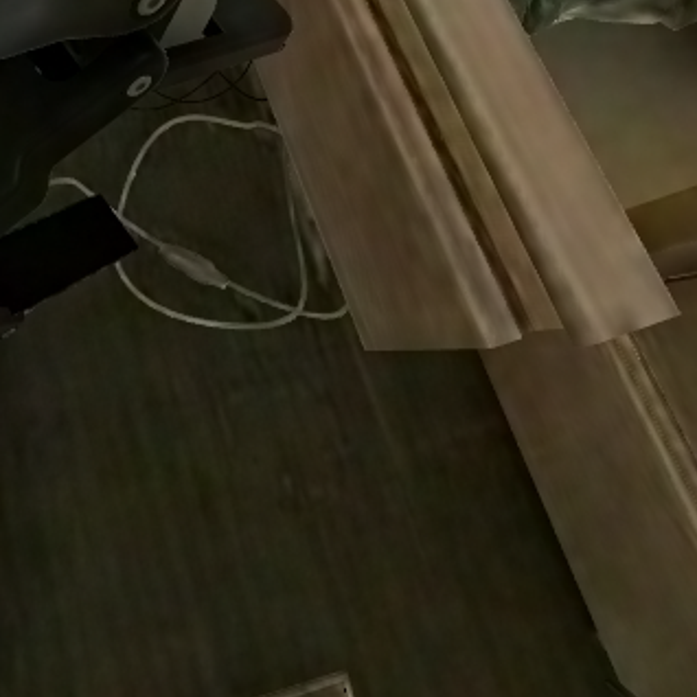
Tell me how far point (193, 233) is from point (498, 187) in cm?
72.9

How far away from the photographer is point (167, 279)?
0.784 meters

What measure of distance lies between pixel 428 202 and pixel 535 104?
0.043 meters

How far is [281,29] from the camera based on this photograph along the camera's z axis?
99 mm

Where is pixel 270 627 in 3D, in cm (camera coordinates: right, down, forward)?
(-10.9, 29.6, 81.8)

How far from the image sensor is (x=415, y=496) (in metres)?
0.854

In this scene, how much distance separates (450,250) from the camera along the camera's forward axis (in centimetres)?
15.5

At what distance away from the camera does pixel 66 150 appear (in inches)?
2.99

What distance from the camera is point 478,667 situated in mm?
868

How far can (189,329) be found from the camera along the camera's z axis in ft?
2.598

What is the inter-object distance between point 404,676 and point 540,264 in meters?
0.814

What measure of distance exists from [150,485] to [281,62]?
0.660 meters

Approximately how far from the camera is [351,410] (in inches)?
32.96

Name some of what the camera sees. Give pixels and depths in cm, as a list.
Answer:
- white power cable (202,266): 77.1 cm

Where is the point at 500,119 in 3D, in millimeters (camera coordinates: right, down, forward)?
(28, -46, 114)
